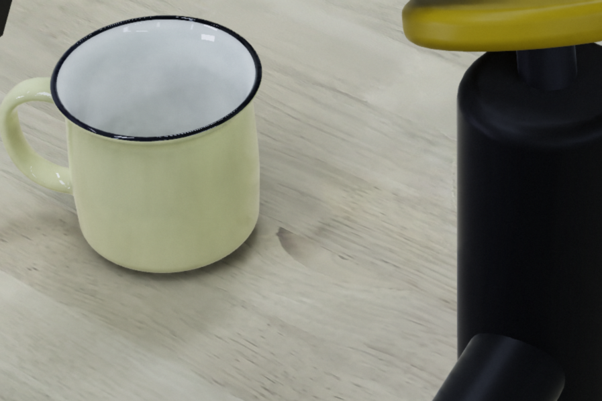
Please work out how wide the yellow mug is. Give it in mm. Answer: 124
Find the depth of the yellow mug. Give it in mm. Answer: 1122
